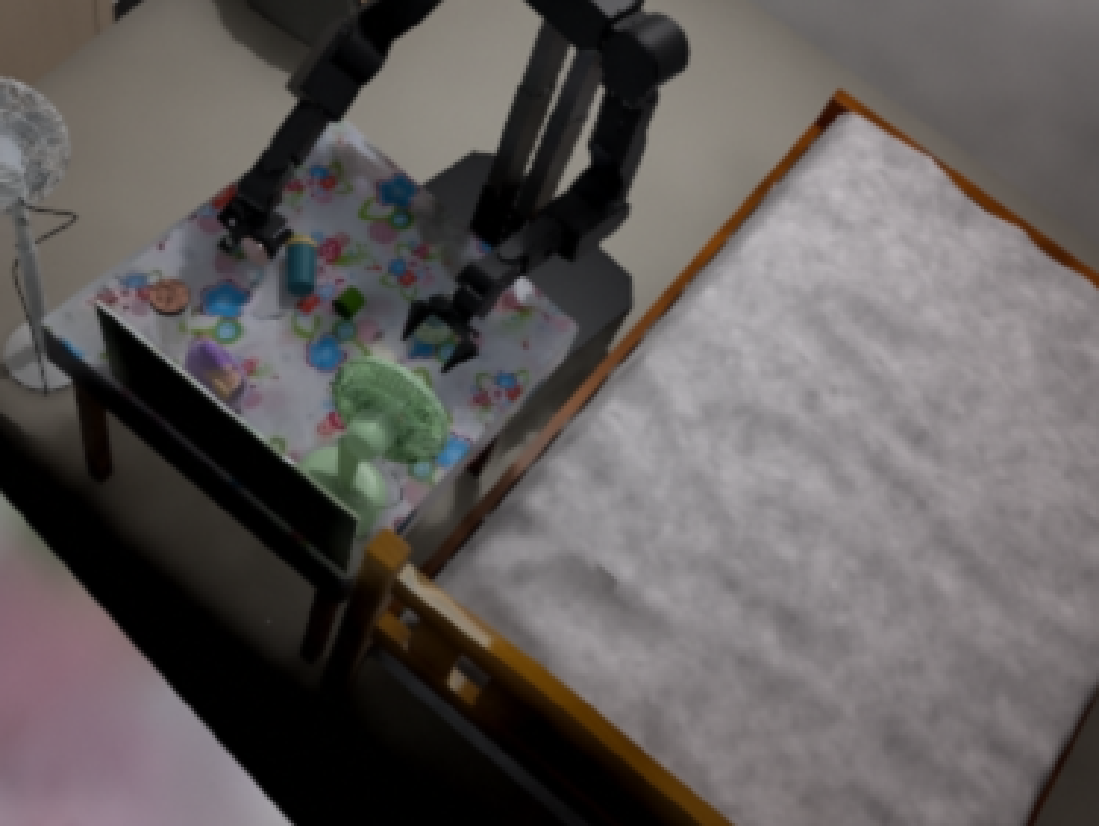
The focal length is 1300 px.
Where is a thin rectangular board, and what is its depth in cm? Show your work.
Location: (242, 451)
Edges: (102, 337), (354, 546)
Size in pixels = sqrt((354 - 102)^2 + (546 - 337)^2) = 327 px
Real size: about 58.0 cm
Depth = focal length * real size / size in pixels = 1300 * 58.0 / 327 = 230.6 cm
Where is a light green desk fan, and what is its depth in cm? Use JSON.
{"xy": [365, 401], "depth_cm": 221.7}
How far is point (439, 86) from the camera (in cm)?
388.2
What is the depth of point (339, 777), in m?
2.889
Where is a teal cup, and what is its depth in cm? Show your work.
Location: (295, 277)
Edges: (301, 238), (301, 296)
Size in pixels = 296 - 238 = 58 px
Real size: about 11.7 cm
Depth = focal length * real size / size in pixels = 1300 * 11.7 / 58 = 262.2 cm
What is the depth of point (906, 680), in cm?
273.2
